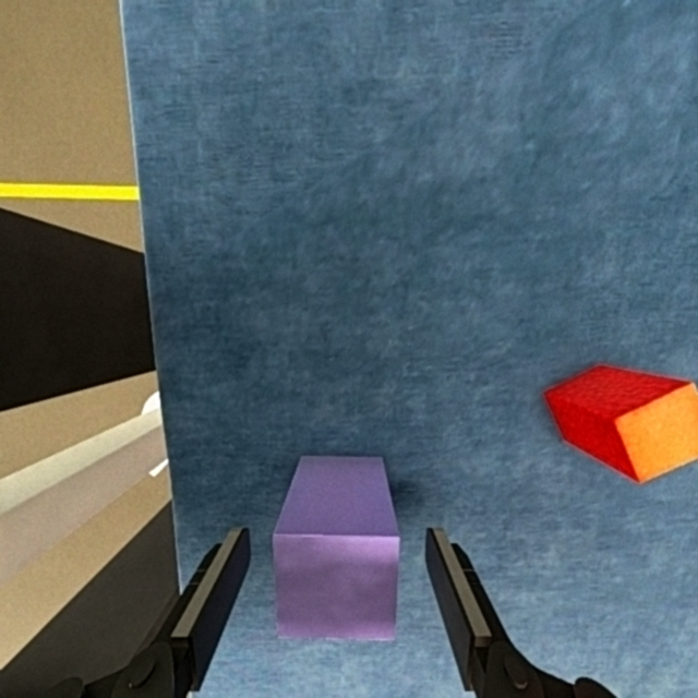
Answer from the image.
Prompt: Compared with the surface at (377,485), is the surface at (110,457) closer to the camera? Answer in JSON.
Response: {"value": false}

Prompt: From where the camera stands, is the surface at (390,505) or the surface at (109,350) closer? Answer in JSON.
Response: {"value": "surface at (390,505)"}

Prompt: Kindly provide the distance between the purple cube located at (325,557) and the red cube located at (636,433). Measure in cm. Answer in JSON.
Response: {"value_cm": 14.1}

